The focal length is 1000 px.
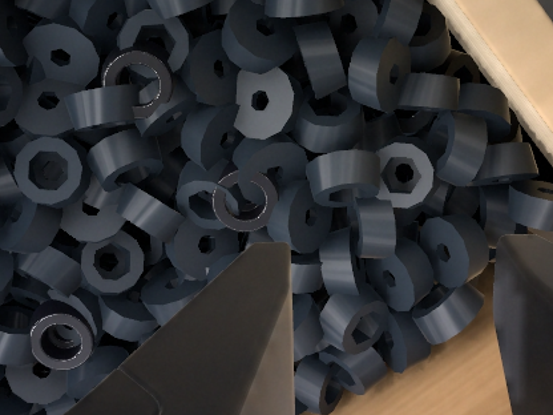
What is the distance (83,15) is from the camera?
0.653 feet

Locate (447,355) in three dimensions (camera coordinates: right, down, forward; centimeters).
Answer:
(3.8, 3.3, 22.0)

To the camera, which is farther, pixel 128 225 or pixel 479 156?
pixel 128 225

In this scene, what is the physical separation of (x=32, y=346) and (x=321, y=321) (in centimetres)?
6.2

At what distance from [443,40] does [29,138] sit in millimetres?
88

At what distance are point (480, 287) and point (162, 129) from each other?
0.271 feet

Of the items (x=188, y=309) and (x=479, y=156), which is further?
(x=479, y=156)

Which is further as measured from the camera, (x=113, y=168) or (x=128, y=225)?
(x=128, y=225)

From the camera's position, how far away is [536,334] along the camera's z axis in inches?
3.65

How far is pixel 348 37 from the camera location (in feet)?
0.685

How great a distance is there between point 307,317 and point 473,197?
45 millimetres

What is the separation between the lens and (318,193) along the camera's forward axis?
0.204m

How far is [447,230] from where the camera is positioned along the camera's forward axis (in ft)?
0.686

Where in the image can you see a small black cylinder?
(114, 59)

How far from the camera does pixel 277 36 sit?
0.200 m

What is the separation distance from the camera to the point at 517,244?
4.05 inches

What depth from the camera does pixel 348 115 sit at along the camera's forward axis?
20.4cm

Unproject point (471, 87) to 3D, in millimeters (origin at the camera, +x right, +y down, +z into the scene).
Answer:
(41, -25, 208)
